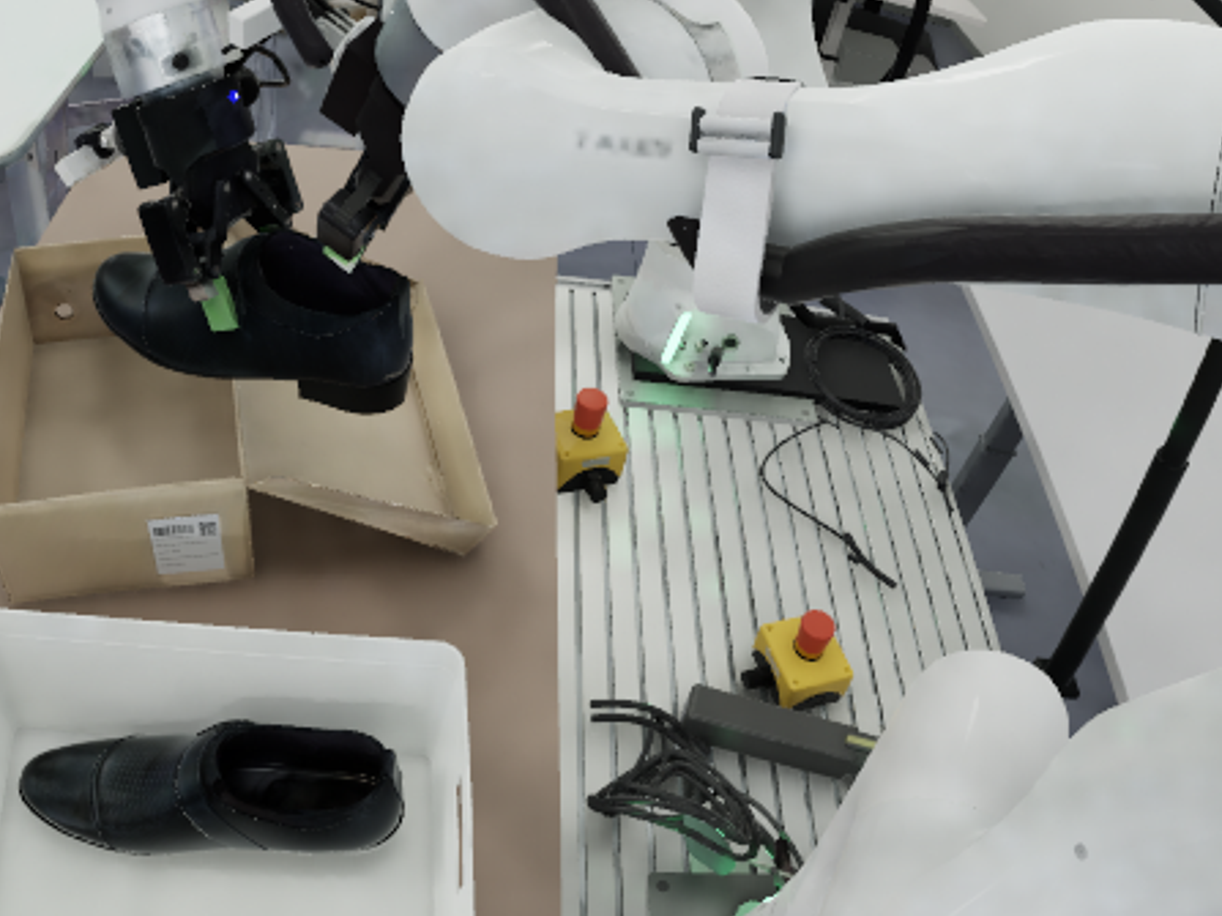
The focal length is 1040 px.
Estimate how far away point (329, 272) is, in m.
0.723
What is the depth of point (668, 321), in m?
1.194
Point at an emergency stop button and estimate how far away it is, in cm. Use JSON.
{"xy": [791, 665], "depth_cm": 94.6}
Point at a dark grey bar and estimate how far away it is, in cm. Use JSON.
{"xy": [780, 745], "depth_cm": 90.4}
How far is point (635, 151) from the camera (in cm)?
34.0
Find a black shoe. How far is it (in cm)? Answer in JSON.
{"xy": [337, 356], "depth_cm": 68.6}
